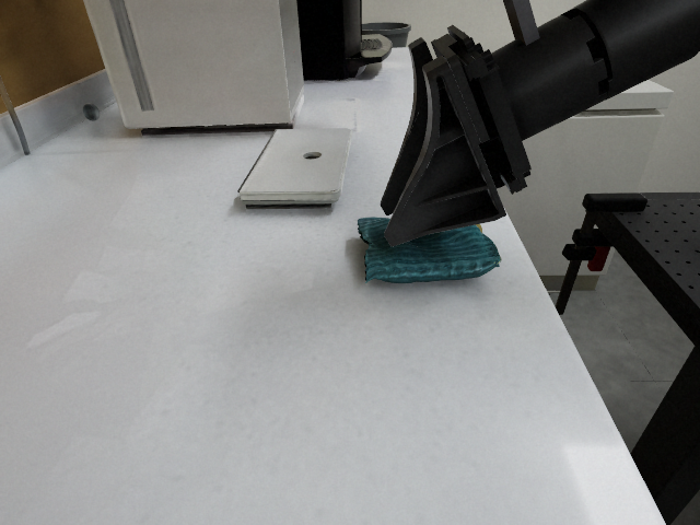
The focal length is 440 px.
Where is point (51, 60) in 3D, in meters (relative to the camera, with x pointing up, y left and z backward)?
(0.311, 0.460, -0.679)

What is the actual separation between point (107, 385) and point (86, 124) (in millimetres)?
593

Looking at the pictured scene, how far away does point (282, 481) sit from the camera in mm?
214

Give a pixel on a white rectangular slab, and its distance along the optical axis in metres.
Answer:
(276,181), 0.442 metres

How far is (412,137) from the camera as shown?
12.38 inches

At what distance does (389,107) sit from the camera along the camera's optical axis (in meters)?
0.721

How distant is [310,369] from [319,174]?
23.7 cm

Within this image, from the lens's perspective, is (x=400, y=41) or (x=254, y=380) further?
(x=400, y=41)

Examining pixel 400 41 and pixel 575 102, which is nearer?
pixel 575 102

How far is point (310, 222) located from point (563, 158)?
3.838ft

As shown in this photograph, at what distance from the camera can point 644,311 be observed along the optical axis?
1.549m

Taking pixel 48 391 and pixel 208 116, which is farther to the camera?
pixel 208 116

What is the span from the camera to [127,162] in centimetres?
56.2

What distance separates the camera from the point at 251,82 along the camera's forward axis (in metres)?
0.588

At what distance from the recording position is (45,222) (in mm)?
437

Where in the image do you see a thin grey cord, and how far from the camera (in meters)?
[9,108], 0.551 meters

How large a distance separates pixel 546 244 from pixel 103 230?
141.4cm

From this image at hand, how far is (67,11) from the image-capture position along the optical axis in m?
0.714

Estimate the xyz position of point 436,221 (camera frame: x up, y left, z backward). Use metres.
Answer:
(0.028, -0.059, -0.297)
